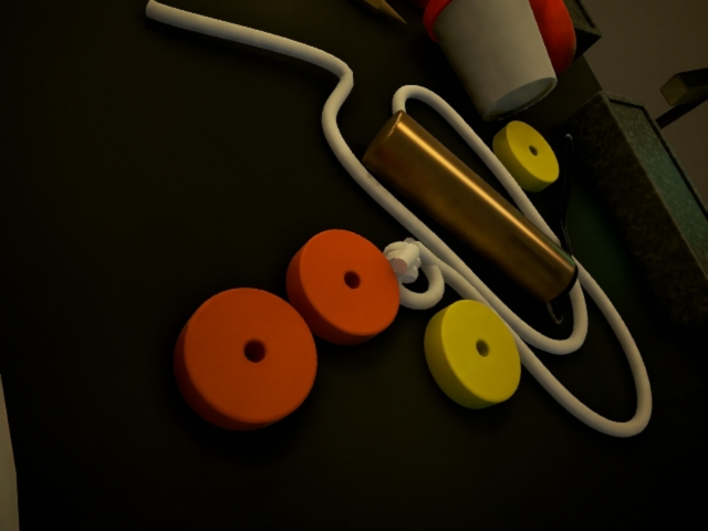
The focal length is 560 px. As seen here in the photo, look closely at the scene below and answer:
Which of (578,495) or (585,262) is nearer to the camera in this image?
(578,495)

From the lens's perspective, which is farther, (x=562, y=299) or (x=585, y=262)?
(x=585, y=262)

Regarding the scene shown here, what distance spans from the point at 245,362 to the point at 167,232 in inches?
1.71

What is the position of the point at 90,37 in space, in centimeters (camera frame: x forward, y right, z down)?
(16.7, -7.9, -6.8)

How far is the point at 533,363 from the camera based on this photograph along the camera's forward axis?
0.20m

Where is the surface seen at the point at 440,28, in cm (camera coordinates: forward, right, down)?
(25.7, 4.0, -10.9)

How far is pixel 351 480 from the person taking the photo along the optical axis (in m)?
0.15

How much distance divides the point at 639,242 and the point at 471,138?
104 millimetres

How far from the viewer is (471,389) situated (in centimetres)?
16.9

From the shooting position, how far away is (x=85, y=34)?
166 mm

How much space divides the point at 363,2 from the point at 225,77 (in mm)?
98

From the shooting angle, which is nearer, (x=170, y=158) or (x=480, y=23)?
(x=170, y=158)

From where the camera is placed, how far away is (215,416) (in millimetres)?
128

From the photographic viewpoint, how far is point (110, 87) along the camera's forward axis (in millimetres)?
162

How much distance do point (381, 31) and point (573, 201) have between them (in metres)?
0.13

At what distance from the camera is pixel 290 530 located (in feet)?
0.43

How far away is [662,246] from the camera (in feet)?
0.88

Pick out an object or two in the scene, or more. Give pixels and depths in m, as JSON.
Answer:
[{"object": "rectangular block", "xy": [666, 233], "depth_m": 0.266}, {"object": "yellow disc", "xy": [475, 347], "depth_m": 0.179}, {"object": "white cord", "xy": [401, 256], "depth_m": 0.173}, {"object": "gold cylinder", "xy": [509, 251], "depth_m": 0.202}, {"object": "orange disc", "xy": [344, 278], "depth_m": 0.169}, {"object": "white tapered container", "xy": [510, 58], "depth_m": 0.241}]
